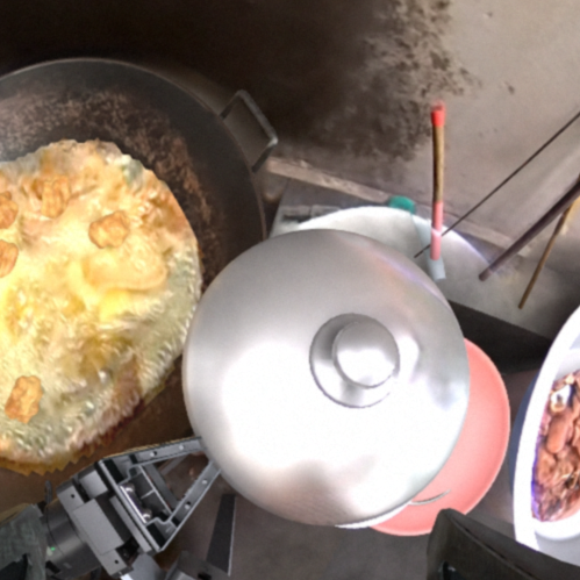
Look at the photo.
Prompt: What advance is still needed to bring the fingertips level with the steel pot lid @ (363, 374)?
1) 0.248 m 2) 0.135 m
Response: 2)

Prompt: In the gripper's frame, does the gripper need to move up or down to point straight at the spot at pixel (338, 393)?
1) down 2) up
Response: 1)

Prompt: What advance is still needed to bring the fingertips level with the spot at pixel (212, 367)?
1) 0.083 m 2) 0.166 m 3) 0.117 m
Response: 2)

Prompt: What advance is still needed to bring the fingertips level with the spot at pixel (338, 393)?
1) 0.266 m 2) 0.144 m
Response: 2)

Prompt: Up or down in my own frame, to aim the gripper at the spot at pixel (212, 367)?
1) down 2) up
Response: 1)

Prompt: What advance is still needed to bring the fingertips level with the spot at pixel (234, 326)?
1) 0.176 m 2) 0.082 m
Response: 1)

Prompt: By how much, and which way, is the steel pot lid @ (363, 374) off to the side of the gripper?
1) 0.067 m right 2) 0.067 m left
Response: 1)

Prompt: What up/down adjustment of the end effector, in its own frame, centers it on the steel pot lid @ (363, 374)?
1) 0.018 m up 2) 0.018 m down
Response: 2)

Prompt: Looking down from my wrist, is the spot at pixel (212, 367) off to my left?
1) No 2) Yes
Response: 2)

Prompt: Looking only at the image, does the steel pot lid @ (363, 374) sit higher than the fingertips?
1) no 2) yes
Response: 2)

